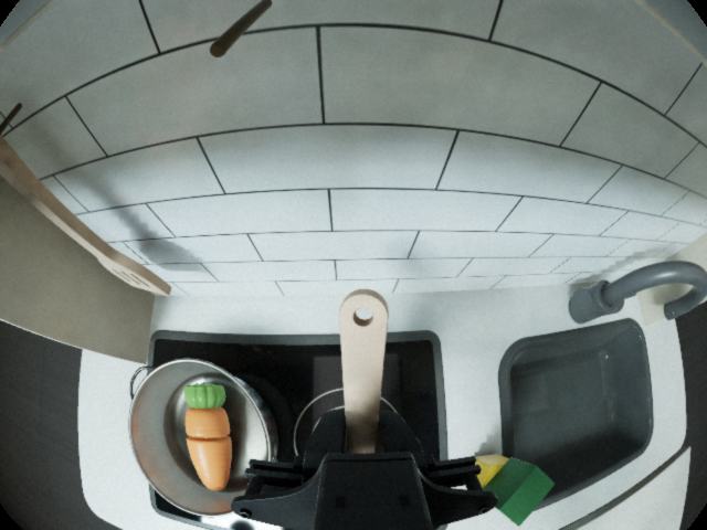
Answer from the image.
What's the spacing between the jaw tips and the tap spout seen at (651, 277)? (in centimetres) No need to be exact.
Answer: Something like 26 centimetres.
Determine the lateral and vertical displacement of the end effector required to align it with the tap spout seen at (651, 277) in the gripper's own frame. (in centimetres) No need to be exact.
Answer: Shift 24 centimetres to the right and 7 centimetres up.
